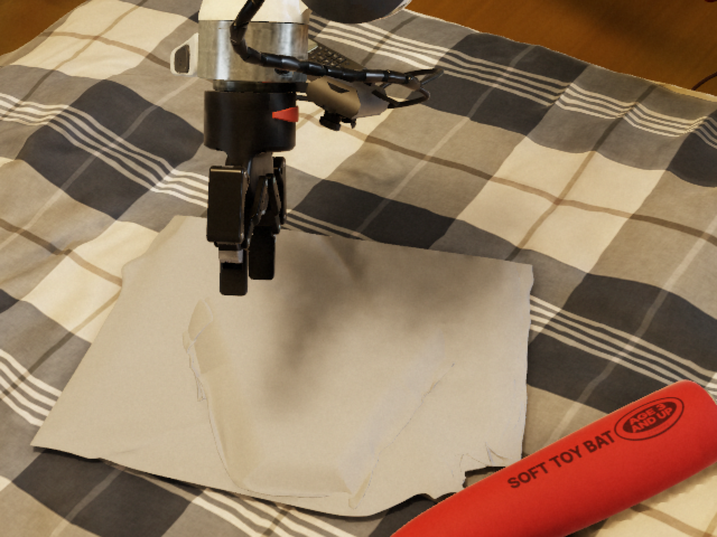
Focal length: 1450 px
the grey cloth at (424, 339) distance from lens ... 132 centimeters
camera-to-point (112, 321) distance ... 139 centimeters
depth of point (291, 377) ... 130 centimeters
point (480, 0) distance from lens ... 287 centimeters
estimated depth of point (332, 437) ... 124 centimeters
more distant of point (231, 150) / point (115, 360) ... point (115, 360)
